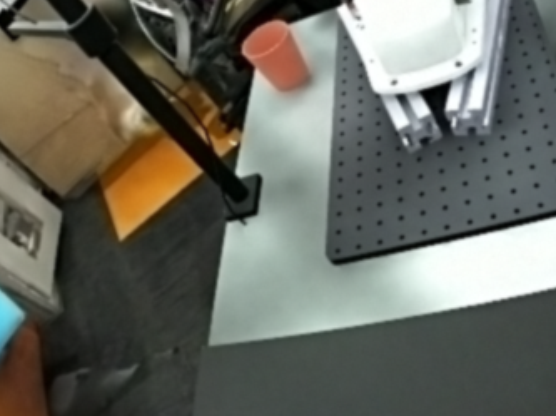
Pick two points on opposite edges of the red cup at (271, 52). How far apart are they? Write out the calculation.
True span ~ 11.0 cm
Opposite edges: (259, 26), (290, 89)
Span in pixels = sqrt((290 - 259)**2 + (89 - 26)**2) = 70 px
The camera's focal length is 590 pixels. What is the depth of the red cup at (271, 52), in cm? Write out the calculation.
Distance from the camera = focal length * true span / span in pixels = 590 * 11.0 / 70 = 92.7 cm
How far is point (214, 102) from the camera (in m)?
2.411
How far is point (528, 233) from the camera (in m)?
0.580
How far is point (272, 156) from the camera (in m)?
0.818
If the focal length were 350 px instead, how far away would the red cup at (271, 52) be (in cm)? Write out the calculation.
Distance from the camera = focal length * true span / span in pixels = 350 * 11.0 / 70 = 55.0 cm
